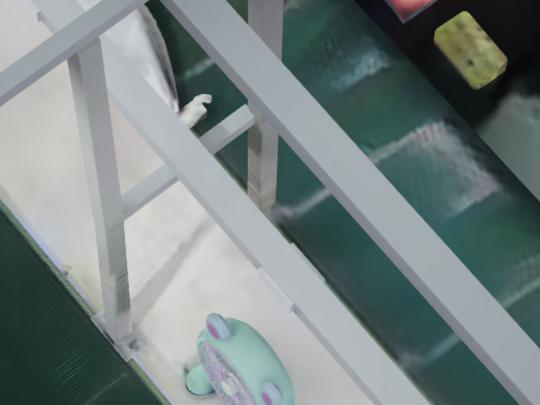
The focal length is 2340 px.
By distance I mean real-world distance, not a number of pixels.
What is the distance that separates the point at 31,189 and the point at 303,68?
0.61m

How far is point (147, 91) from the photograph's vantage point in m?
4.04

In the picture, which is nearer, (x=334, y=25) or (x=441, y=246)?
(x=441, y=246)

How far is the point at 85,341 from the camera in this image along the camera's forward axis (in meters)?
4.56

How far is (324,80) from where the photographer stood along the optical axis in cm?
477.2

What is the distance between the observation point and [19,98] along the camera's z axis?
4.75 metres

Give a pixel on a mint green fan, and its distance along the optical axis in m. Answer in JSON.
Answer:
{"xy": [222, 359], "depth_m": 4.397}

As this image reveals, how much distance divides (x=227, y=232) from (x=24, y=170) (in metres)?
0.82

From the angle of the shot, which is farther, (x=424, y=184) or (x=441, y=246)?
(x=424, y=184)

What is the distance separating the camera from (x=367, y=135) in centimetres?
472.7

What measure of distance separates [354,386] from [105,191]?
890mm

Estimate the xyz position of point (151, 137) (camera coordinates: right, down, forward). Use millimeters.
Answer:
(-204, -111, 4015)

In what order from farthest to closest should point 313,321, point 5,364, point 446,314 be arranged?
point 5,364 → point 313,321 → point 446,314

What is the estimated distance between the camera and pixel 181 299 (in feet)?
15.06

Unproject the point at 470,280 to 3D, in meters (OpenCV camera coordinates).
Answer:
(0.276, 0.108, 3.220)

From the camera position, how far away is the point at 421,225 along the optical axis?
324.9 centimetres

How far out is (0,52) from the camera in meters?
4.79

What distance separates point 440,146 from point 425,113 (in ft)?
0.26
